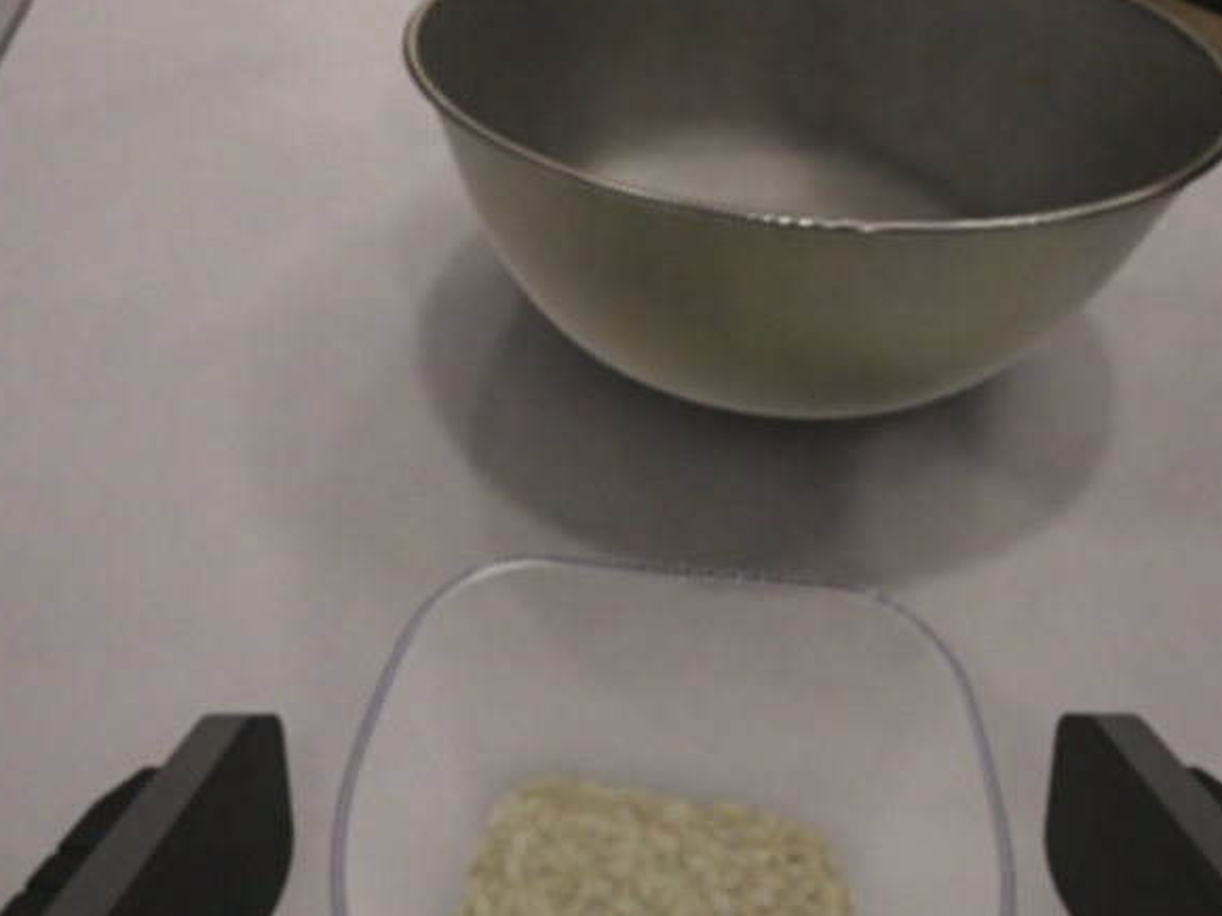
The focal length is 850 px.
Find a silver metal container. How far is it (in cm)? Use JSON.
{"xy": [735, 241], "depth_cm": 16.2}
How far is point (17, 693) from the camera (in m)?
0.178
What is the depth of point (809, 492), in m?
0.224
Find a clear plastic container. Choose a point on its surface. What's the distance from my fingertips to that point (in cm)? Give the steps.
Where the fingertips would meet: pixel (668, 747), depth ≈ 10.1 cm
Clear plastic container: pixel (912, 754), depth ≈ 11.2 cm
Forward = object depth - fingertip depth = 11.2 - 10.1 = 1.1 cm
Right of the fingertips ≈ 3.3 cm
Down from the fingertips ≈ 0.6 cm
Straight-line distance = sqrt(forward^2 + right^2 + down^2) = sqrt(1.1^2 + 3.3^2 + 0.6^2) = 3.5 cm
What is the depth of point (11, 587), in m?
0.198
